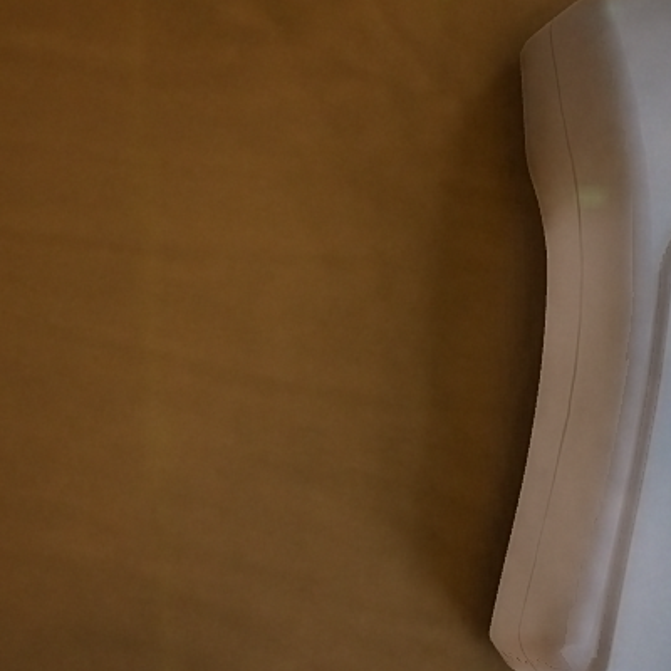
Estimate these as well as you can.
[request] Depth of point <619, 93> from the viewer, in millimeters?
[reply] Roughly 199mm.
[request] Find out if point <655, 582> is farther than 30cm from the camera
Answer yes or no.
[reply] No.
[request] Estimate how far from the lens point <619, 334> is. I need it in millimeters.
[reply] Roughly 188mm.
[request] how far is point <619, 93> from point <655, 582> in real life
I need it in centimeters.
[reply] Roughly 8.2cm.
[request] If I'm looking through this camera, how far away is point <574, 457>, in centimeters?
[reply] The camera is 19.0cm from point <574, 457>.
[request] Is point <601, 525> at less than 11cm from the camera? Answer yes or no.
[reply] No.
